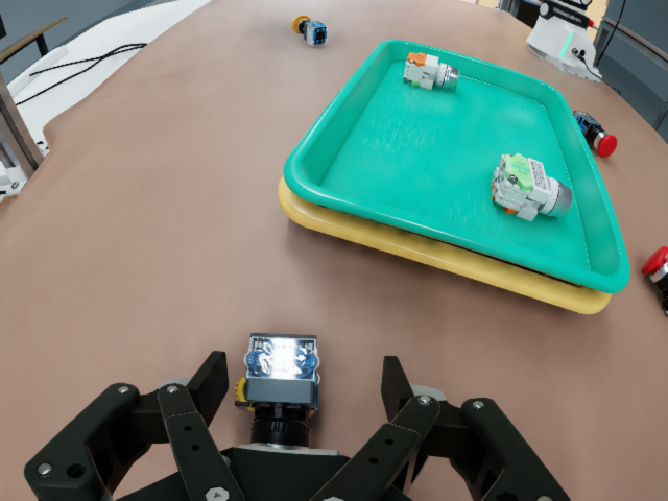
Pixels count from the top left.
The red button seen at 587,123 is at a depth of 35 centimetres.
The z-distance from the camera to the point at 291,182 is 19 centimetres.
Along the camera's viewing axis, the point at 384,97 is 31 centimetres out.
